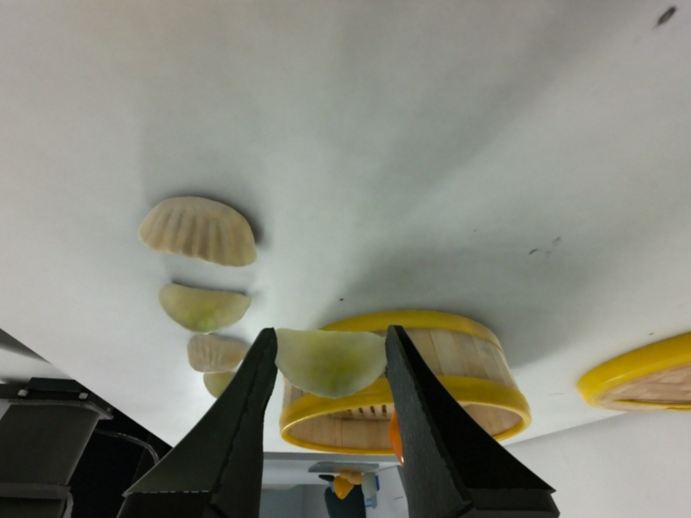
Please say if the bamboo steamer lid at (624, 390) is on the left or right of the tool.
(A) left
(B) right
(B)
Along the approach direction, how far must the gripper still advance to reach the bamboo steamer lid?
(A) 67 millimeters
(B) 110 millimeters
(A)
